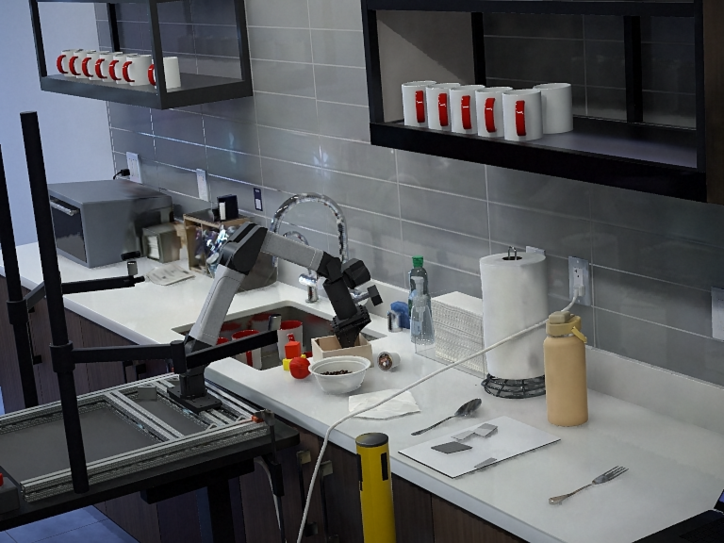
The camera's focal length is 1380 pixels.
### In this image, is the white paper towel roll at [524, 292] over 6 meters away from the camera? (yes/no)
no

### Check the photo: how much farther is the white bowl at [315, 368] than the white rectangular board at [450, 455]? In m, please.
0.51

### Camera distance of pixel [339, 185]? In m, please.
4.10

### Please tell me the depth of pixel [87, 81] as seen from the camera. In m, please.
4.81

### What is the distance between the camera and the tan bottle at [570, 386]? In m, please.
3.04

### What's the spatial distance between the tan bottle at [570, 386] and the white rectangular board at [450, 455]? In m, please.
0.32

